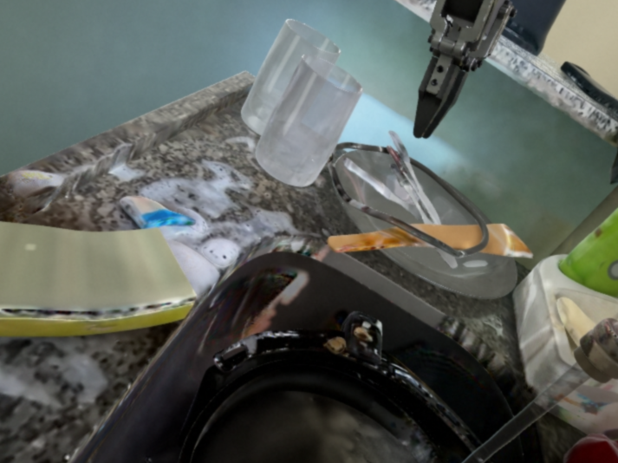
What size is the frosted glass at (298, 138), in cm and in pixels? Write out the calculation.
Physical size ≈ 13.0 cm
Edges: (278, 180), (335, 65)
Apparent size = sqrt((335 - 278)^2 + (180 - 65)^2) = 128 px
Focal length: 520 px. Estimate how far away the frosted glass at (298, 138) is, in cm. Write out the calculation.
Distance = focal length * physical size / apparent size = 520 * 13.0 / 128 = 52.8 cm
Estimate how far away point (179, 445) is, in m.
0.402
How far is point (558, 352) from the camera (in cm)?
45.3
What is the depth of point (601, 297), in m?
0.543
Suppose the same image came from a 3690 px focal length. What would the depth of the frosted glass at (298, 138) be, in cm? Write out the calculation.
Distance = focal length * physical size / apparent size = 3690 * 13.0 / 128 = 374.8 cm
